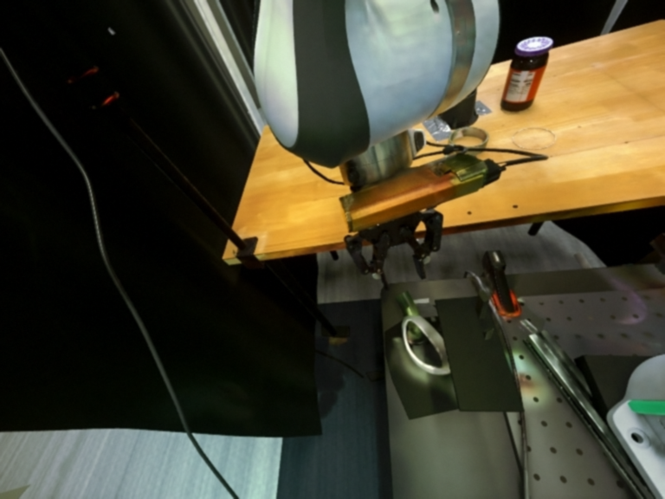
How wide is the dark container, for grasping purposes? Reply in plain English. Best guess: 74 mm.
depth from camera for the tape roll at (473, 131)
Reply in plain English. I'd say 610 mm.
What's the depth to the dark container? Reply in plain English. I'd estimate 598 mm.
